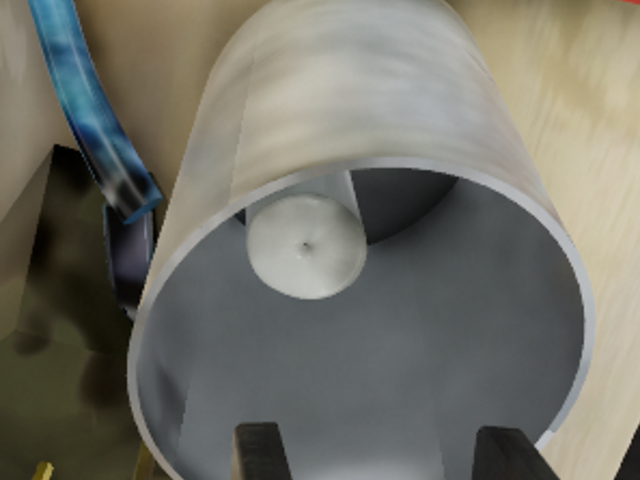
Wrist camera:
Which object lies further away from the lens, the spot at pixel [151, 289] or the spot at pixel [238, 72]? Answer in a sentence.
It's the spot at pixel [238, 72].
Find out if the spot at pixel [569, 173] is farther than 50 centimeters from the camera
no
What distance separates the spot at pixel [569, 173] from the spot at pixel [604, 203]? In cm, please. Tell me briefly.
Looks like 1.7 centimeters.
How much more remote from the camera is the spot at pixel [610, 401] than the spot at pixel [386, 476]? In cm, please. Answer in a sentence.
The spot at pixel [610, 401] is farther by 14.9 centimeters.
